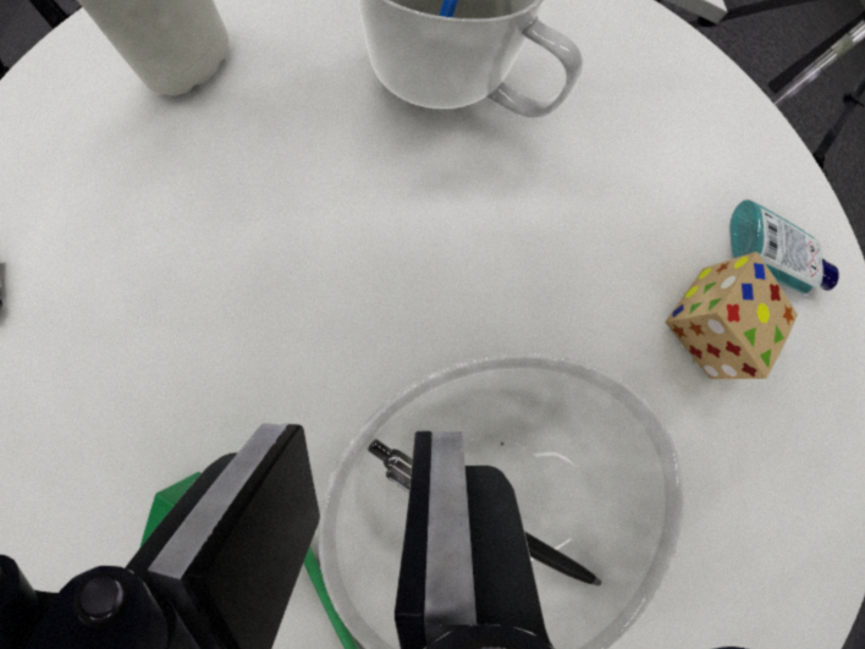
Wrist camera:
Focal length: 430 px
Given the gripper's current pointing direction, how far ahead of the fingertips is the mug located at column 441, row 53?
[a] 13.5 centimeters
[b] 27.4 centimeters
a
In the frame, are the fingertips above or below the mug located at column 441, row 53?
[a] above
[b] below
b
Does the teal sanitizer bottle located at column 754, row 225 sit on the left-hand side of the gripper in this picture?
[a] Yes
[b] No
b
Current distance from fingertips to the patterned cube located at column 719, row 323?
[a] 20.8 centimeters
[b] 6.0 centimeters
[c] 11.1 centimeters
a
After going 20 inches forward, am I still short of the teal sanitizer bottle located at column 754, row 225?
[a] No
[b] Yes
a
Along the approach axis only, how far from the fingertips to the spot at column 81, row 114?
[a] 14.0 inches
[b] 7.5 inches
b
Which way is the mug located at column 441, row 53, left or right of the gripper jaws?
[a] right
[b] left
a
